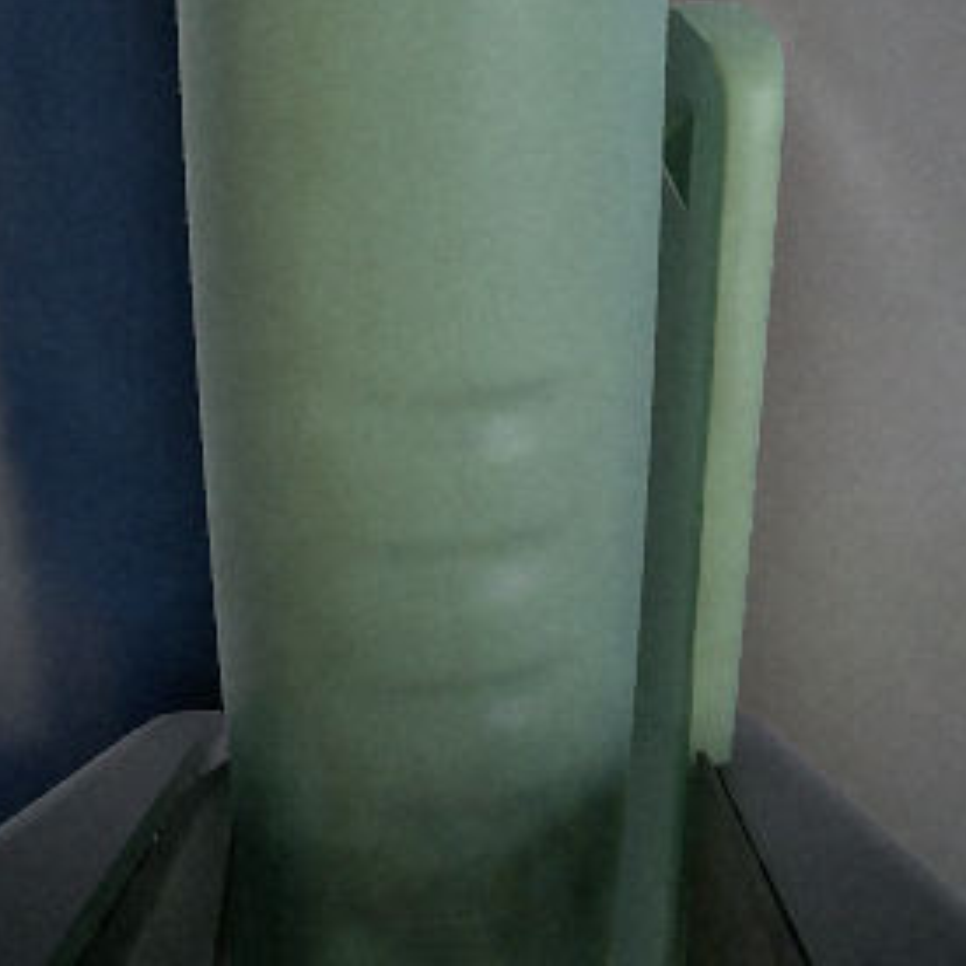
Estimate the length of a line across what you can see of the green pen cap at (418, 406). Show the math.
True span ≈ 1.7 cm
Edge pixels: (200, 406), (759, 406)
Apparent span = 759 − 200 = 559 px
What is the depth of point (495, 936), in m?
0.068
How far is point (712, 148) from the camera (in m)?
0.059
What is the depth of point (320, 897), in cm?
6.7
